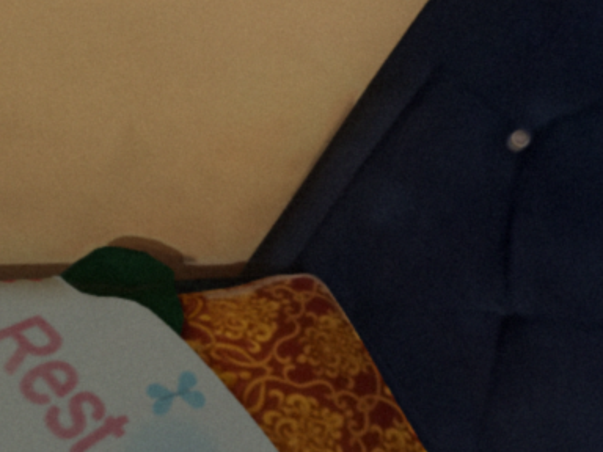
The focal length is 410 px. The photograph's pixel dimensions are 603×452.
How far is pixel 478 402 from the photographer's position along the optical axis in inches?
22.91

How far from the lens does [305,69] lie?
694mm

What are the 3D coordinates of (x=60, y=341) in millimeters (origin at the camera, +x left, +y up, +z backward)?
(246, -118, -438)

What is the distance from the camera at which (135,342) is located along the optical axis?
0.475m

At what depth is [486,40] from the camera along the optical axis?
1.931 ft

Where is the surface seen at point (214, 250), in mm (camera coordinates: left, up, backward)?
(192, -52, -948)

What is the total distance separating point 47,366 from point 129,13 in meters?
0.436

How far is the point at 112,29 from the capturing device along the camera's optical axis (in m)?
0.548

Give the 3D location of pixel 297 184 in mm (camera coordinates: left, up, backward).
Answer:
(2, 94, -891)

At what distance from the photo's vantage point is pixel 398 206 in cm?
67.9

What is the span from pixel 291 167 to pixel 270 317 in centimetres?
32.8

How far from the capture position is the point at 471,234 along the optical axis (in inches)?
23.25

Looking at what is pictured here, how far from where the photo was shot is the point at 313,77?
711 mm

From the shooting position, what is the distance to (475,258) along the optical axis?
58.8 centimetres
